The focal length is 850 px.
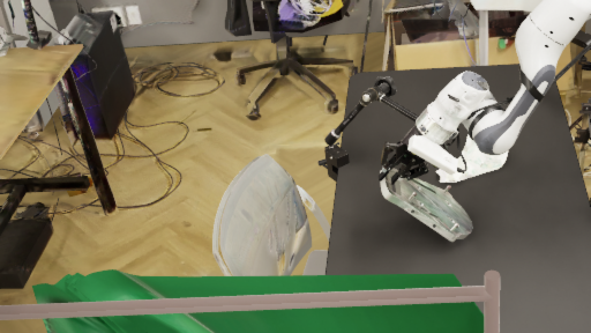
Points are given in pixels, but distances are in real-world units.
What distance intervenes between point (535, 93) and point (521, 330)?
0.538 meters

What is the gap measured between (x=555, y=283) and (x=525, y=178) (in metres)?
0.432

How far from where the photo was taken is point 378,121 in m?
2.737

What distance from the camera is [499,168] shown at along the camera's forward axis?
244.5 centimetres

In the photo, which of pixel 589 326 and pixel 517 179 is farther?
pixel 517 179

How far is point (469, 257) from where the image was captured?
215.7cm

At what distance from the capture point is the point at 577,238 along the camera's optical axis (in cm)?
216.4

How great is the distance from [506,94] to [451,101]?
86.2 cm

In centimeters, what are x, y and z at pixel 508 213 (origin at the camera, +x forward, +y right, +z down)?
(228.0, 56.9, 12.5)

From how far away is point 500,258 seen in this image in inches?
84.21

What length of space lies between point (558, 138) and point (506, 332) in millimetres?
819

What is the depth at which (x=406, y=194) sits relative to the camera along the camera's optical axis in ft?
7.058

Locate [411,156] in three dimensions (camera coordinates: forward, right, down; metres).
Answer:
(2.109, 0.286, -0.024)

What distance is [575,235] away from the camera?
7.139 feet

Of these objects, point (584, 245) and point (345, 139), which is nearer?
point (584, 245)

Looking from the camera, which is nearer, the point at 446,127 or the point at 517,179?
the point at 446,127

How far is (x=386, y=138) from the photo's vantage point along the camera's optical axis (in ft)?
8.706
